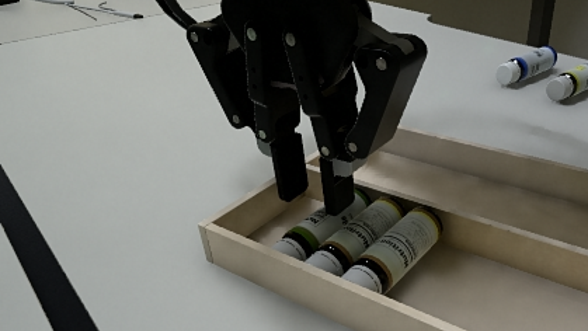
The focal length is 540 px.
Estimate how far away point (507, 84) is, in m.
0.552
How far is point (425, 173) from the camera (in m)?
0.398
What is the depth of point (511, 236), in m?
0.294
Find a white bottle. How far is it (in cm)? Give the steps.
Position in the image: (381, 260)
Edge pixels: (386, 232), (415, 262)
Span in pixels = sqrt((415 - 386)^2 + (262 - 232)^2) = 42 px
Actual span ≈ 2.2 cm
Distance = focal length * actual span / span in pixels = 540 * 2.2 / 42 = 28.3 cm
